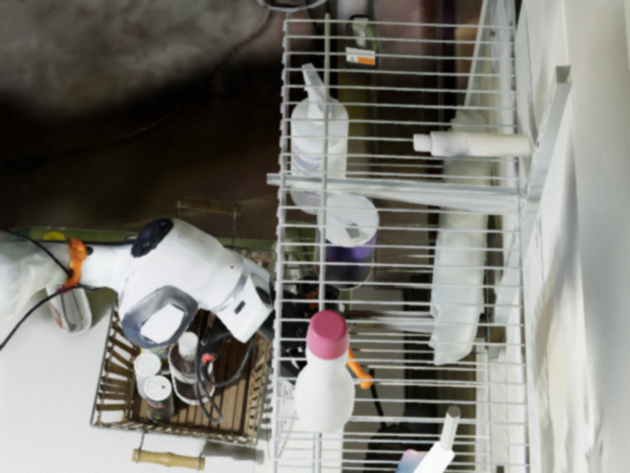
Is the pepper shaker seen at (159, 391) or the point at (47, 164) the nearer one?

The pepper shaker seen at (159, 391).

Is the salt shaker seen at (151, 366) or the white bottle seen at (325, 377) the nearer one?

The white bottle.

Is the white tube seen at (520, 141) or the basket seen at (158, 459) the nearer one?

The white tube.

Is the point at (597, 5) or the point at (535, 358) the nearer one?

The point at (597, 5).

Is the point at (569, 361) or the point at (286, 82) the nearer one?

The point at (569, 361).

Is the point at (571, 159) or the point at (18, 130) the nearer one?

The point at (571, 159).

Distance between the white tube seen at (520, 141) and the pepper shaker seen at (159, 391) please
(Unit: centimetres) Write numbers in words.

Seventy-nine centimetres.

